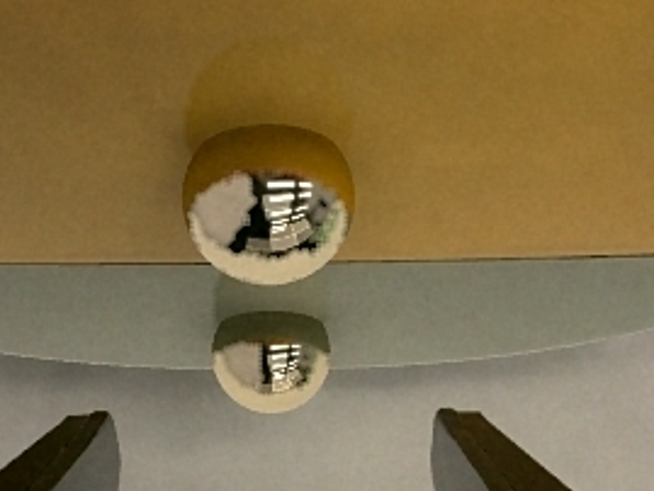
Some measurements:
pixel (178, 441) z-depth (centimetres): 28
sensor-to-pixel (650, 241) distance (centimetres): 19
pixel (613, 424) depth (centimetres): 29
